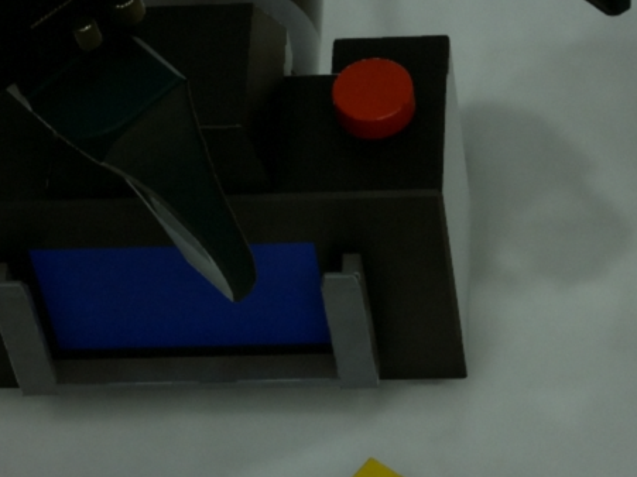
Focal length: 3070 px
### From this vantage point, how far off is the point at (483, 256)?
About 67.0 centimetres.

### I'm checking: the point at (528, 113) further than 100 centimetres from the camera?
No.

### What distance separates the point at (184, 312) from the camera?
About 63.4 centimetres.

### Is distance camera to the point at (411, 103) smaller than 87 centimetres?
Yes.

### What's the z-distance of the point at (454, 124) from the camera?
About 63.1 centimetres.

